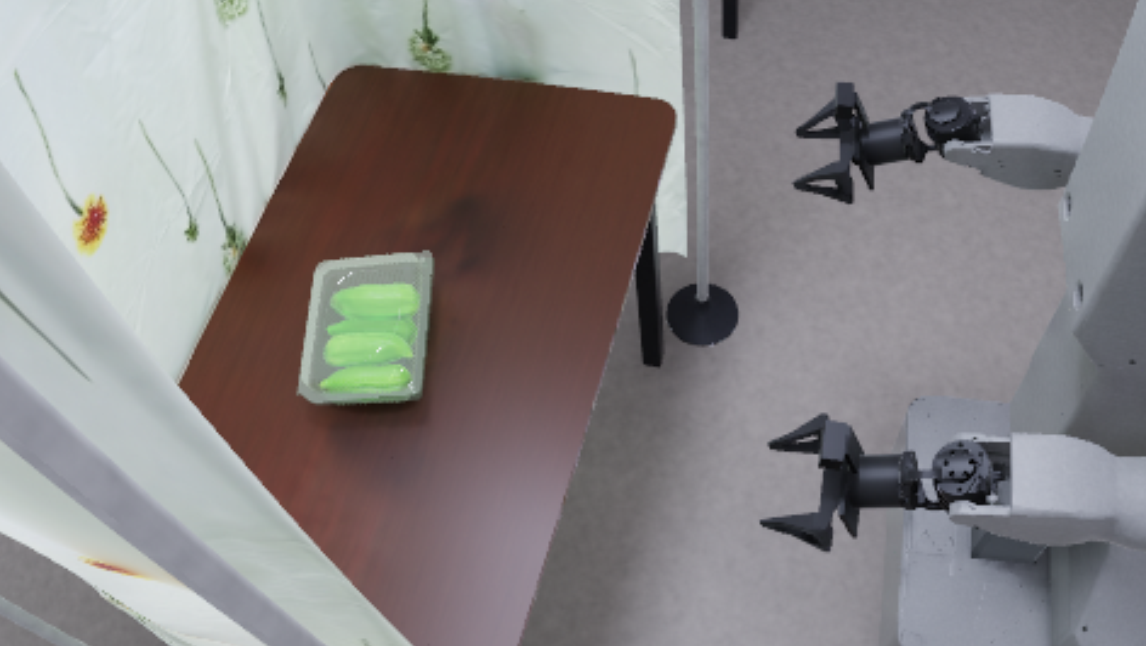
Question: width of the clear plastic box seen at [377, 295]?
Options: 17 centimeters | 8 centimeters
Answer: 17 centimeters

